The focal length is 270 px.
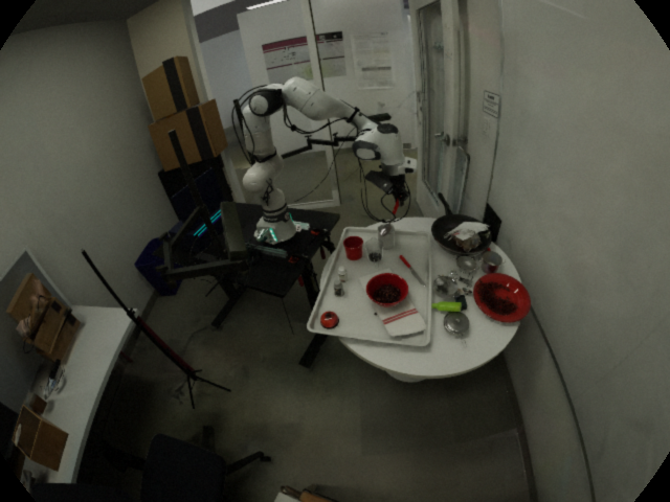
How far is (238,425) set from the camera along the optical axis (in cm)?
132.5

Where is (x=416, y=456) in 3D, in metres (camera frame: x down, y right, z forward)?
(1.087, 0.429, 1.087)

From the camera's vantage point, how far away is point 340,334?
92.1cm

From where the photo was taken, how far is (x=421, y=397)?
4.416 feet

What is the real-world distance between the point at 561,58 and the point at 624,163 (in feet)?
1.507

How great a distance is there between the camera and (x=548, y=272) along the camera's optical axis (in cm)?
91.7

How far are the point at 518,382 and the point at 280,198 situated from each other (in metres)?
1.579

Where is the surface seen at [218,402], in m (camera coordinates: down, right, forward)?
(0.984, -0.759, 1.447)

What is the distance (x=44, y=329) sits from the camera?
809 millimetres

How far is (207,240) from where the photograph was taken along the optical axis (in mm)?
1378

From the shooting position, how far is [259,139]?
0.938 metres

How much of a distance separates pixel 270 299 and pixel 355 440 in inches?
49.56

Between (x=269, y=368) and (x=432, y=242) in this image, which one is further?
(x=269, y=368)

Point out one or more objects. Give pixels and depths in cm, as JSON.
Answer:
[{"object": "striped cloth", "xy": [405, 321], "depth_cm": 93.5}, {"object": "red mug", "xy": [357, 243], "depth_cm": 126.6}, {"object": "white cloth", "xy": [470, 232], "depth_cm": 113.5}, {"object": "red plate", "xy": [518, 290], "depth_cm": 94.4}, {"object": "office chair", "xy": [181, 471], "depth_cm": 79.5}, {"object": "red bowl", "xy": [394, 280], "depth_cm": 106.3}]

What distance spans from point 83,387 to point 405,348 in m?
1.522

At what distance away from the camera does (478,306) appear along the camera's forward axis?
91.9 centimetres

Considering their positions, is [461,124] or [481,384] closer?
[481,384]
